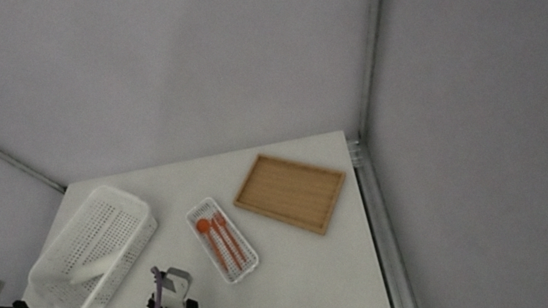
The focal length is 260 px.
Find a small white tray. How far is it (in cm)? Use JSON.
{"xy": [212, 202], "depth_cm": 82.5}
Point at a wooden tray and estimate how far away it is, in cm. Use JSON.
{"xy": [300, 224], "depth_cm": 69.7}
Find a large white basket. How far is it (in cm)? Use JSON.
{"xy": [41, 275], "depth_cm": 78.7}
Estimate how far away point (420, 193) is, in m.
0.512
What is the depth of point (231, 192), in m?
0.843
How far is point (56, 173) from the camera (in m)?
1.037
